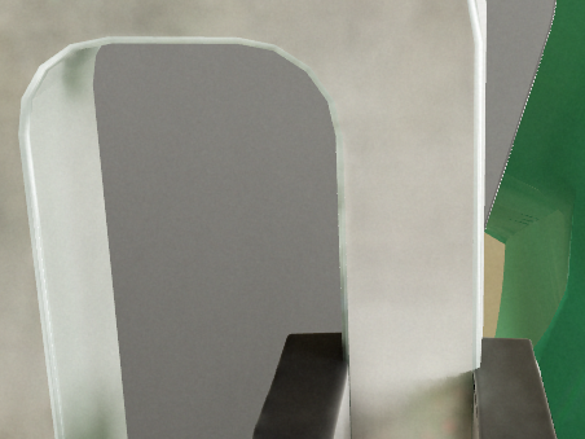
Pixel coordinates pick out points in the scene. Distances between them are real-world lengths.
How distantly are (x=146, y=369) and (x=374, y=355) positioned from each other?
348 mm

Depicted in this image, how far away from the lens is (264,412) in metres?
0.111

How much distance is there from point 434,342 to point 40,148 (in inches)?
1.72

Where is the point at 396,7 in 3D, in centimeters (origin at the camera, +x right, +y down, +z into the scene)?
(0.9, -1.9, 10.9)

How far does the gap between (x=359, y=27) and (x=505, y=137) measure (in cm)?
48.7

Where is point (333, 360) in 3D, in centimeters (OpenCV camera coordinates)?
(0.4, 1.4, 12.3)

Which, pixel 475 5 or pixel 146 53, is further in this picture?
pixel 146 53

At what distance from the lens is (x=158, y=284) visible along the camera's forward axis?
456 mm

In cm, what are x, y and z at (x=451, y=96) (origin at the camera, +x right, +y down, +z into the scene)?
(1.5, -1.1, 11.1)

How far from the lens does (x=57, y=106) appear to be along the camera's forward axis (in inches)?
5.00

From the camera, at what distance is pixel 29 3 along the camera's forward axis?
11.5 cm

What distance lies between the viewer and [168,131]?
44.4cm

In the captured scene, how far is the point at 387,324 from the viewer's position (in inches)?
4.73

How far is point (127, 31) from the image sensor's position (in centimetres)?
11.4

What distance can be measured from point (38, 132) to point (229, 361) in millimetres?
373

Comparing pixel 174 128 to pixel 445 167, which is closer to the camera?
pixel 445 167

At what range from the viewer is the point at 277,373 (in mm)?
121

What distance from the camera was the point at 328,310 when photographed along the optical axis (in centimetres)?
52.4
